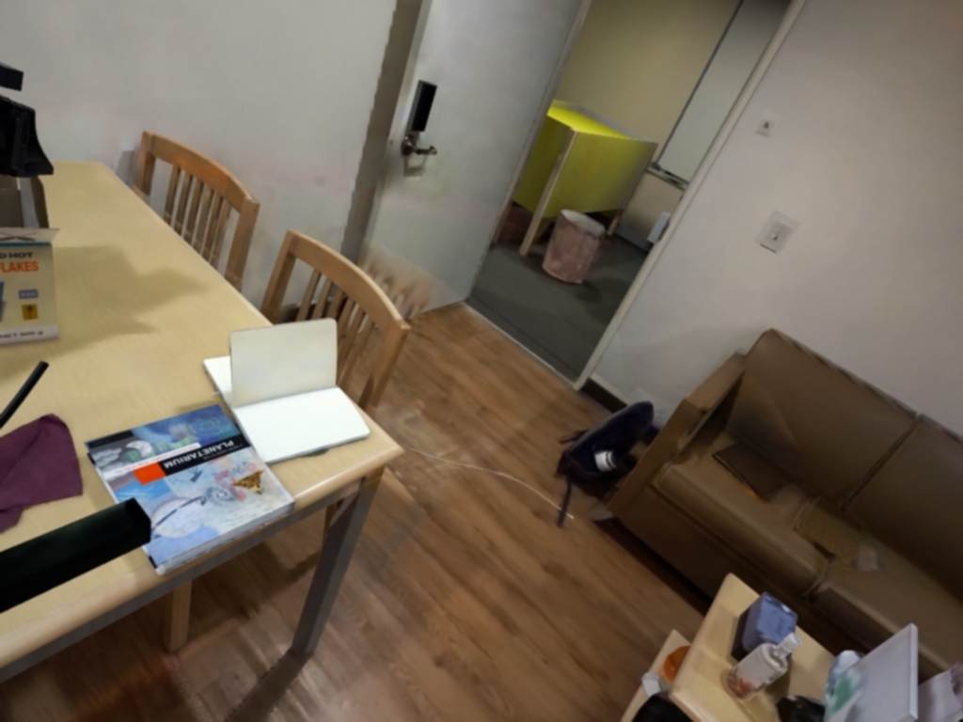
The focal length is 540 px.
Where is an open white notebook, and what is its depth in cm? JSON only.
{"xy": [307, 409], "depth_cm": 101.3}
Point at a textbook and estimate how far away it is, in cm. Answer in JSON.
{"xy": [197, 475], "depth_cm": 80.7}
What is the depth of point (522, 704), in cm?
150.0
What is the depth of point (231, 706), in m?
1.265
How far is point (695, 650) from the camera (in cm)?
131.4
